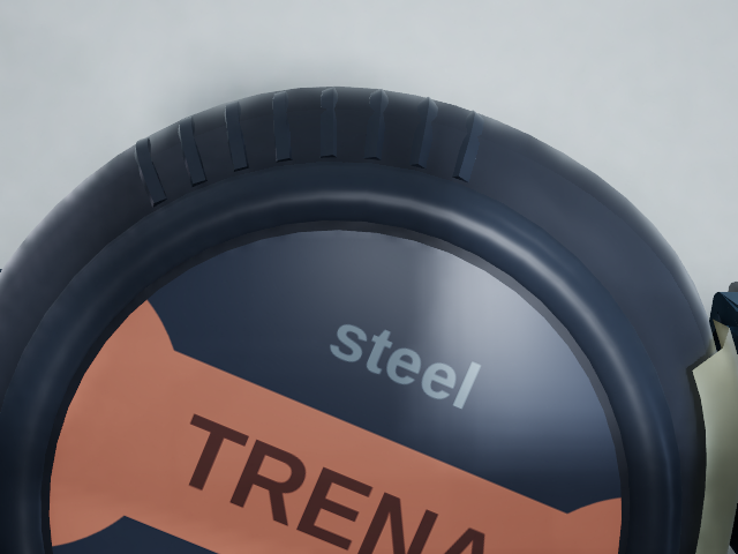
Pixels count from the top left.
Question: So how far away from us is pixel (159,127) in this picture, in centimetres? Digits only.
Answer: 11.0

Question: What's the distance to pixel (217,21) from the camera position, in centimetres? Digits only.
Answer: 10.8

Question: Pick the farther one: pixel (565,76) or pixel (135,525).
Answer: pixel (565,76)

